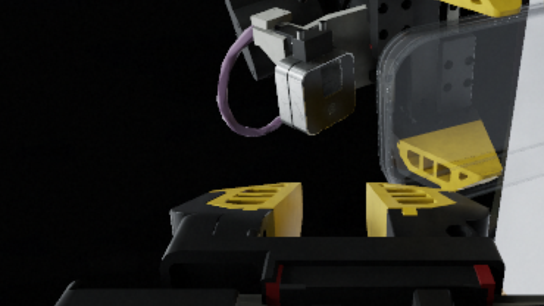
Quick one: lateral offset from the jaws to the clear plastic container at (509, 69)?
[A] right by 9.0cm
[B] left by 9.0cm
[A]
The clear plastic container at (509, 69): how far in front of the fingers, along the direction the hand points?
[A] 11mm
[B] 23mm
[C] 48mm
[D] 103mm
[D]
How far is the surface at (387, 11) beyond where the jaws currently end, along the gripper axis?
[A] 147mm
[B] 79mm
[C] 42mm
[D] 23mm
[A]
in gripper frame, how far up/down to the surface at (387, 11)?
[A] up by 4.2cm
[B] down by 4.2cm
[A]
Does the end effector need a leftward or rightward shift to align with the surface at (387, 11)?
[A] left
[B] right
[B]
